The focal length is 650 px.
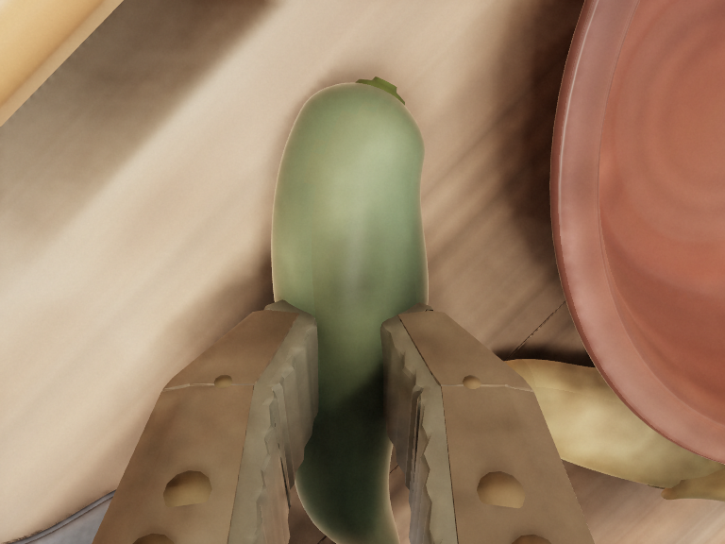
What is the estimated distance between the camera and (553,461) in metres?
0.10

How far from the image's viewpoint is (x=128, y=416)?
18.0cm

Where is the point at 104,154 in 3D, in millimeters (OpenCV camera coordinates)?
(-62, -28, 157)

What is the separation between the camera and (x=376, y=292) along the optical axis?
0.421 ft

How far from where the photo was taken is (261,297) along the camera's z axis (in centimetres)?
17.7

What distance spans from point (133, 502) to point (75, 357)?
91 mm

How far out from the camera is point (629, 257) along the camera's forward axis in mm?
183

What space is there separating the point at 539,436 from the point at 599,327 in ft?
0.12

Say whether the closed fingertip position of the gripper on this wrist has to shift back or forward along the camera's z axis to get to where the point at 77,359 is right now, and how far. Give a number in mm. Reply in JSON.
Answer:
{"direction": "forward", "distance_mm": 20}

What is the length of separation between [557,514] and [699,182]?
0.443 feet

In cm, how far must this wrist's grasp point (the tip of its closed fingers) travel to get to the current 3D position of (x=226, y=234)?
4.2

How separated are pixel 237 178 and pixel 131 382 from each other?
63 mm

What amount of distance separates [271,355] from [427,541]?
0.05 metres

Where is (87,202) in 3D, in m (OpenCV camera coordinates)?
(-0.067, -0.017, 0.160)

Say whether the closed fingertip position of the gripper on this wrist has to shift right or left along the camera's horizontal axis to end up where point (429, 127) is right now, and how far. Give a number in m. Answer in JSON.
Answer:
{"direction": "right", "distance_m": 0.020}

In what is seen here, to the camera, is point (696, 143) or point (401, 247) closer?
point (401, 247)

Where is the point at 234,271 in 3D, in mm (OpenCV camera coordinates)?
(-34, 0, 174)

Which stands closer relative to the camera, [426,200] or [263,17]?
[263,17]

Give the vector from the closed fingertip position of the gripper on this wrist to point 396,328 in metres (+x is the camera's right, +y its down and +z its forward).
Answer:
(0.009, 0.001, -0.024)

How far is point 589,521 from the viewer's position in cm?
23.1

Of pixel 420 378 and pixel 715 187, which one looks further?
pixel 715 187

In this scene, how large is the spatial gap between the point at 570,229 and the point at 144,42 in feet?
0.34

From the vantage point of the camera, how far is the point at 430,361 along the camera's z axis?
0.389ft

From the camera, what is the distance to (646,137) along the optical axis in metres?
0.18

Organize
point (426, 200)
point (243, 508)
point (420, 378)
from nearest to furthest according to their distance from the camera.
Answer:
point (243, 508) → point (420, 378) → point (426, 200)

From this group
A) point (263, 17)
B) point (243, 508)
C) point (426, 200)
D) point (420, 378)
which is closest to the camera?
point (243, 508)

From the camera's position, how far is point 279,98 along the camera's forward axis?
0.16 m
